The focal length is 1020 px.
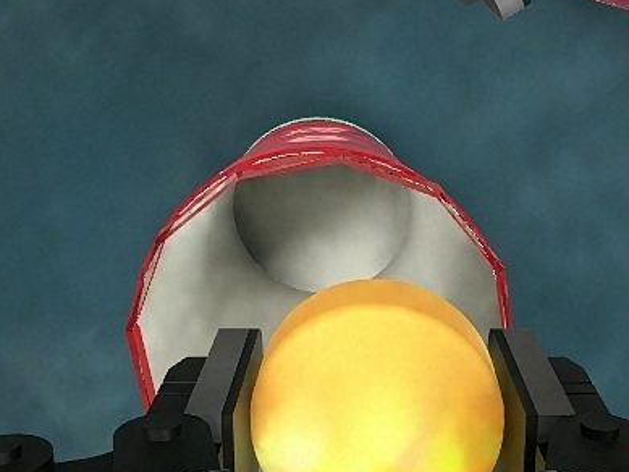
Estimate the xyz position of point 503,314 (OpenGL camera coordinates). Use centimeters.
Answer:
(3.8, -1.6, -20.1)

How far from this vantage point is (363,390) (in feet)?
0.49

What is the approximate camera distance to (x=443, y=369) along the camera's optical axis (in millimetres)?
150

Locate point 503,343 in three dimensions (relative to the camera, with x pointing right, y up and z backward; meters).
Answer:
(0.030, -0.017, -0.158)

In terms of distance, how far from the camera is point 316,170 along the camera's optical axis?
0.29 meters

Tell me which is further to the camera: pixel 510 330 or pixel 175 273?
pixel 175 273

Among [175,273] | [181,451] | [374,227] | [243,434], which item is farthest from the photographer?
[374,227]

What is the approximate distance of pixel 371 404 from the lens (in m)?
0.15

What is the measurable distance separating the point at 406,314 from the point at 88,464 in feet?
0.16

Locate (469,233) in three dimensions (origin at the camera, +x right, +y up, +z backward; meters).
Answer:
(0.031, 0.000, -0.203)

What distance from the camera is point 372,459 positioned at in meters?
0.15

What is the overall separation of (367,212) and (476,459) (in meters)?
0.15

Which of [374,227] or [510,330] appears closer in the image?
[510,330]

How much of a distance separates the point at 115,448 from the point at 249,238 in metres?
0.17

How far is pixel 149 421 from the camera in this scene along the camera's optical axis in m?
0.13

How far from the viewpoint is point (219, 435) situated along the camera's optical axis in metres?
0.14

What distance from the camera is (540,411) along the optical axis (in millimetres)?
134

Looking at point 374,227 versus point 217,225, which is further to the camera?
point 374,227

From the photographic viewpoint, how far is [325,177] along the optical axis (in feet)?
0.96

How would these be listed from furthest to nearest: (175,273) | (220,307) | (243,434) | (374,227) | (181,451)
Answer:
(374,227)
(220,307)
(175,273)
(243,434)
(181,451)

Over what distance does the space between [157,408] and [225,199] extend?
0.14 m

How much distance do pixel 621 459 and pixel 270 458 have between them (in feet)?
0.18
